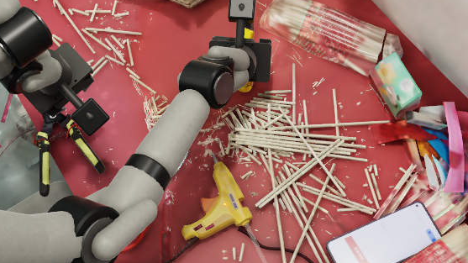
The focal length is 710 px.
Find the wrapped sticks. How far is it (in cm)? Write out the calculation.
Pixel: (296, 18)
Opposite edges: (268, 5), (378, 55)
Span in pixels = sqrt((378 - 268)**2 + (55 - 5)**2) = 121 px
Real span ~ 21.3 cm
Distance from the camera = focal length * real span / span in pixels = 710 * 21.3 / 121 = 125.0 cm
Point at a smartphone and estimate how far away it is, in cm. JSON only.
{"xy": [357, 251], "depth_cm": 108.8}
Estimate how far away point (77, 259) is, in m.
0.830
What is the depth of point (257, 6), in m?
1.308
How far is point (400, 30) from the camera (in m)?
1.262
